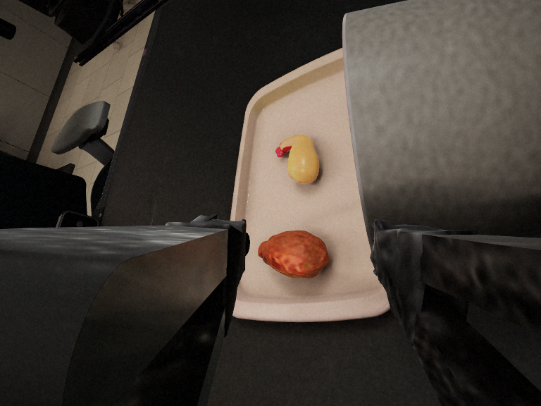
The point at <351, 190> is at a depth of 0.28 metres.
From the viewpoint of this photo, the reddish oval toy at <294, 248> is 0.25 metres away.
The camera depth at the point at <162, 283> is 0.03 metres.
The distance between the lens and the point at <80, 32> is 0.76 metres.
Between the point at <136, 101> and the point at <162, 283>, the distance is 0.61 metres.
